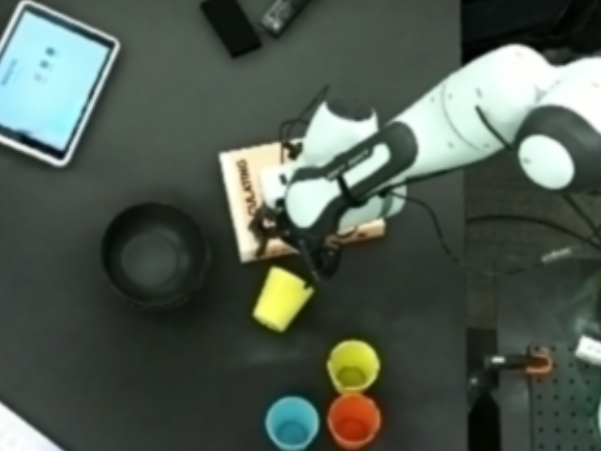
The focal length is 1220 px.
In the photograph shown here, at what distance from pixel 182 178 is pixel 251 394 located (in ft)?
1.31

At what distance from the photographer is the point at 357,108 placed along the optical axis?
1701 mm

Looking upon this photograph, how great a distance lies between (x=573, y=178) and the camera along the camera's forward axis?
4.379ft

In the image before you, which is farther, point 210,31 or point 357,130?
point 210,31

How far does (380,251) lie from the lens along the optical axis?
2.05 meters

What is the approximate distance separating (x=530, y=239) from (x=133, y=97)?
1.11 meters

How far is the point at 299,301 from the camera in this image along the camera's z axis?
76.95 inches

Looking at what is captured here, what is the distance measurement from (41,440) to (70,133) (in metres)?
0.53

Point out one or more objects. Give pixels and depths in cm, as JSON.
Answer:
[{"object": "yellow cup", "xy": [282, 297], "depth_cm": 194.2}, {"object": "tablet", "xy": [20, 105], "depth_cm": 209.4}, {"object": "black bowl", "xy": [160, 263], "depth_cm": 200.7}]

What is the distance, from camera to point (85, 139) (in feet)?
6.98

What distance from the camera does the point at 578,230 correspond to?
2.87 metres

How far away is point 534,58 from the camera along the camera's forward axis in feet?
4.67

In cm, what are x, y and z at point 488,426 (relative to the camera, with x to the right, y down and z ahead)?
(39.7, 42.5, 258.0)

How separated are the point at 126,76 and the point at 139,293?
42.8cm

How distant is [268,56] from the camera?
86.63 inches

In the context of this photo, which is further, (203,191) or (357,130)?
(203,191)

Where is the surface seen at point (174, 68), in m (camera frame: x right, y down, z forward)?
(-0.225, -0.280, 2.188)

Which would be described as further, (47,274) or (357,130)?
(47,274)
